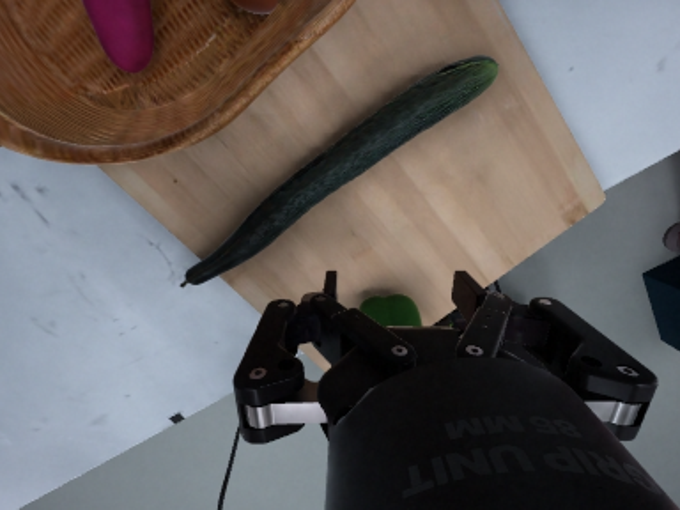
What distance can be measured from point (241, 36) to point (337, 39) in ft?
0.255

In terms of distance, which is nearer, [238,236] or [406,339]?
[406,339]

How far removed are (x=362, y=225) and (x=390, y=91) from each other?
0.124 metres

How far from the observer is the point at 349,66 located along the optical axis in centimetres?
26.6

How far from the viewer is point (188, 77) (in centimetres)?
25.8

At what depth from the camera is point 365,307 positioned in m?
0.311

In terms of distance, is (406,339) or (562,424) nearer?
(562,424)

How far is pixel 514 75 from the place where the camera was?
0.889 feet

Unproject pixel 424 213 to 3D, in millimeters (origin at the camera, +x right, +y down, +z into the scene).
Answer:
(85, -42, 310)

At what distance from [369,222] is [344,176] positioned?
64mm

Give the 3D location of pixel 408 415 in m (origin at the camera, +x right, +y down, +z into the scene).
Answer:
(0.015, 0.034, 0.066)

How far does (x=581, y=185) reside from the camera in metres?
0.305

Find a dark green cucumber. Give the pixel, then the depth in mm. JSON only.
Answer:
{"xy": [468, 75], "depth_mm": 240}

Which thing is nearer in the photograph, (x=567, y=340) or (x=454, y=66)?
(x=567, y=340)

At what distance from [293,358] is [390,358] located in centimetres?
3.5

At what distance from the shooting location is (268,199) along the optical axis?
276mm

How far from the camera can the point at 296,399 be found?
0.350 ft

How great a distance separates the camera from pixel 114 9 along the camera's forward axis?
0.216 meters
